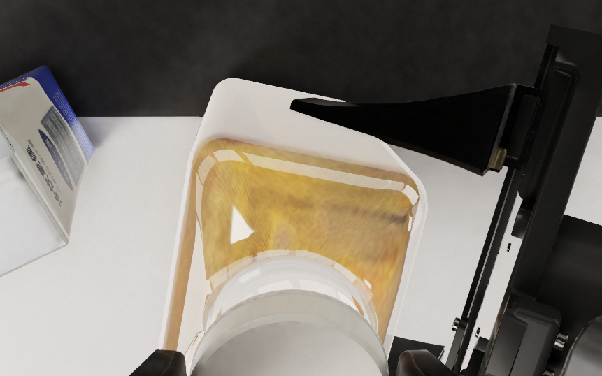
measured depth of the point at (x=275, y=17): 10.5 in
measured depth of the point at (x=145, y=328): 11.5 in
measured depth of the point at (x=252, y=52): 10.5 in
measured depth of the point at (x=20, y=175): 6.5 in
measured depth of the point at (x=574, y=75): 7.3 in
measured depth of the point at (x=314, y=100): 8.7 in
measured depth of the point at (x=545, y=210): 6.9 in
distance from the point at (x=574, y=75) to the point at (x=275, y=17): 4.9 in
